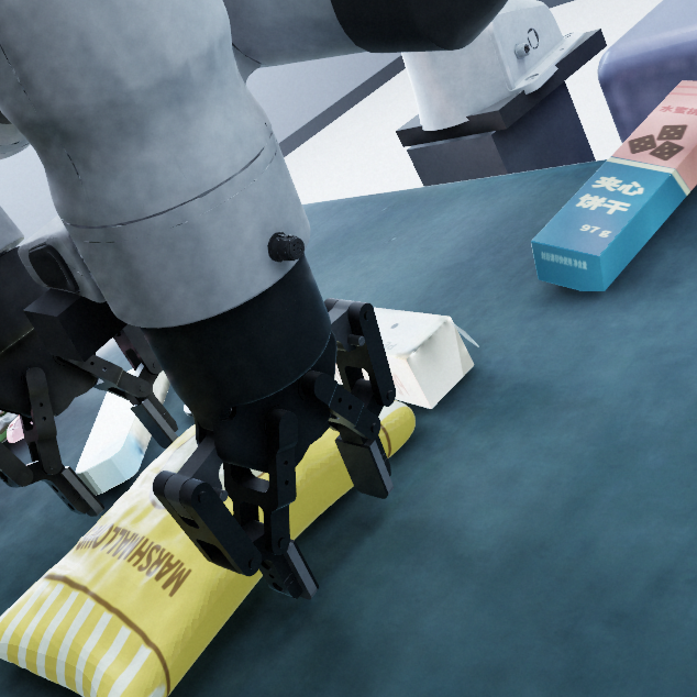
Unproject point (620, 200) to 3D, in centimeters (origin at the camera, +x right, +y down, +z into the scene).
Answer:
(18.0, -9.8, 62.5)

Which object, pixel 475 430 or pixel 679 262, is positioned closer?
pixel 475 430

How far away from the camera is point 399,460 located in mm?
544

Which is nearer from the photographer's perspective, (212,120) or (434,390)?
(212,120)

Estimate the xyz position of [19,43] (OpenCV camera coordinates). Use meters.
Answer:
(-0.103, -0.096, 0.299)

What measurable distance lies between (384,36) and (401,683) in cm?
25.8

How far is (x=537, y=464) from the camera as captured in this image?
47.9 centimetres

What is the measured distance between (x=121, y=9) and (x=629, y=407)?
314mm

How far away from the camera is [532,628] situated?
0.387 meters

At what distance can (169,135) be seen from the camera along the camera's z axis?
1.062 ft

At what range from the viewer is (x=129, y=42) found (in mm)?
302

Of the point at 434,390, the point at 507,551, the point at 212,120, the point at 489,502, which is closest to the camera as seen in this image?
the point at 212,120

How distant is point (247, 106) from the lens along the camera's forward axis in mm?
348

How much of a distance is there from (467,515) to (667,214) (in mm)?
292

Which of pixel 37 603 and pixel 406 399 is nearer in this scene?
pixel 37 603

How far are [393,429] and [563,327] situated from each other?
129 millimetres

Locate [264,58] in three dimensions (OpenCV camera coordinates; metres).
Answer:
(-0.034, -0.118, 0.387)

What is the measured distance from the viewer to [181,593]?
47.6cm

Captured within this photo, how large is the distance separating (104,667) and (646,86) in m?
0.756

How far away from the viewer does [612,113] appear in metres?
0.990

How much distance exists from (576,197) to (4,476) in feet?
1.374

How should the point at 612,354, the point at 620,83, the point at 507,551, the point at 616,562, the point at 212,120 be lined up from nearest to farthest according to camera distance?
the point at 212,120
the point at 616,562
the point at 507,551
the point at 612,354
the point at 620,83

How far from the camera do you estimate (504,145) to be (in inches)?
40.51
